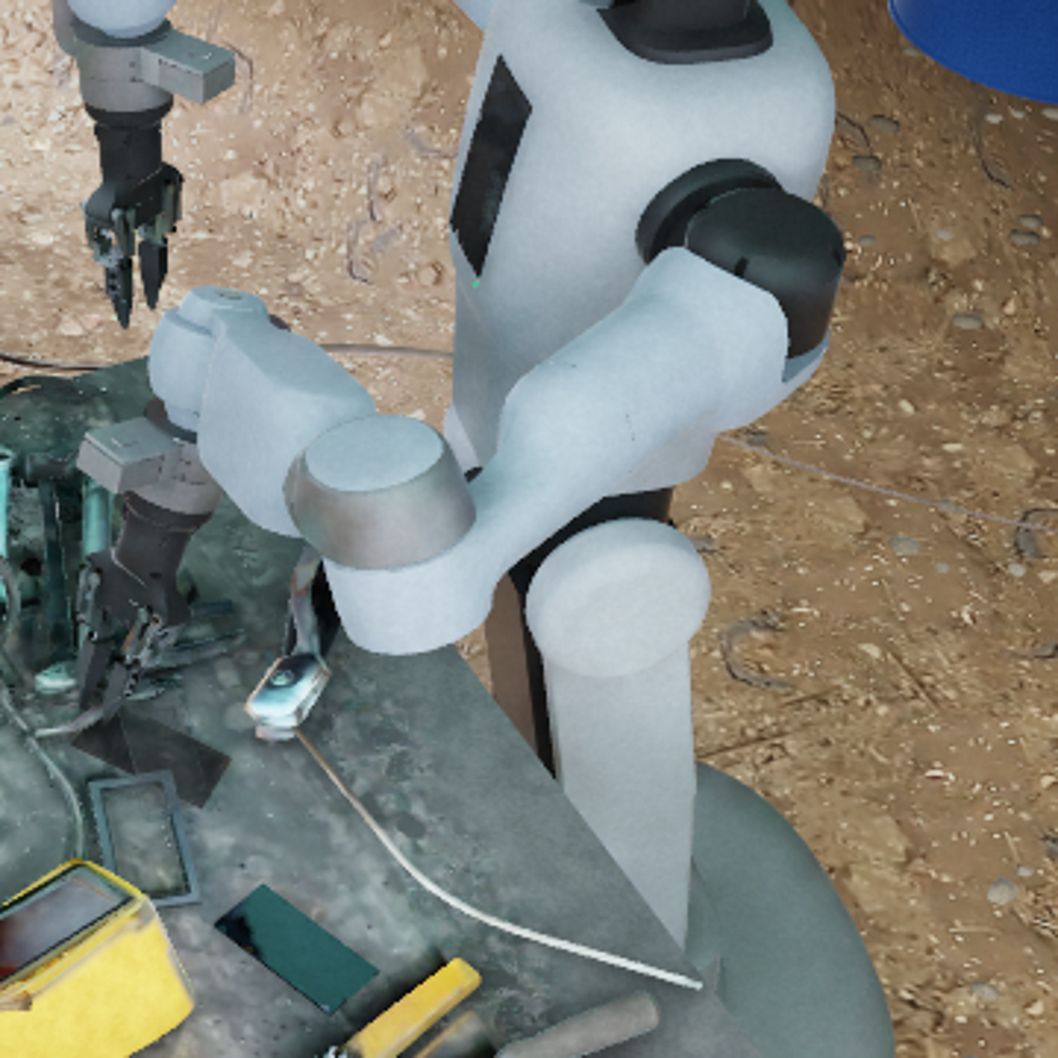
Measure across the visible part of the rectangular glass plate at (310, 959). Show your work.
Physical size ≈ 10.8 cm
Opposite edges: (238, 903), (355, 993)
Size in the image = sqrt((355 - 238)^2 + (993 - 903)^2) = 148 px
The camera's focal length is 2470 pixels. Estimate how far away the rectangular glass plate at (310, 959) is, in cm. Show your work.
Depth = focal length * physical size / size in the image = 2470 * 10.8 / 148 = 180.2 cm
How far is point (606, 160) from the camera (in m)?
1.63
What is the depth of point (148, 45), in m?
1.85
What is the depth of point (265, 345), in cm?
160.4
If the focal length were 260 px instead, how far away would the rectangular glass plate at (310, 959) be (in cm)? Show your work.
Depth = focal length * physical size / size in the image = 260 * 10.8 / 148 = 19.0 cm
